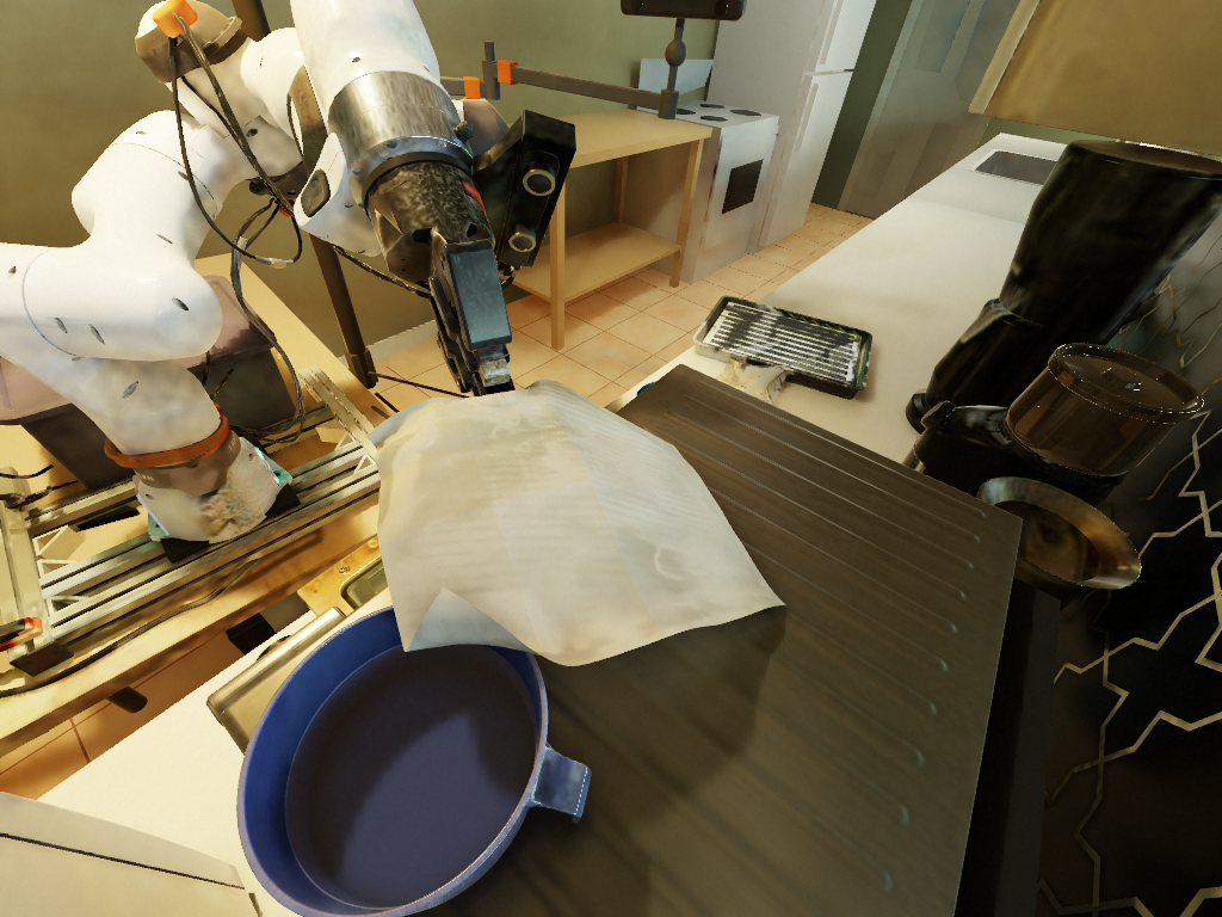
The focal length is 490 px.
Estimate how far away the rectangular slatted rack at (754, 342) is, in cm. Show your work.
True span ~ 28.6 cm
Edges: (716, 321), (856, 361)
Span in pixels = sqrt((856 - 716)**2 + (361 - 321)**2) = 146 px
Depth = focal length * true span / span in pixels = 490 * 28.6 / 146 = 96.0 cm
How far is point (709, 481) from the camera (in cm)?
36.1
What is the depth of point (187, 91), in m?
0.573
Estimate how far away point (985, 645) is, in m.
0.281
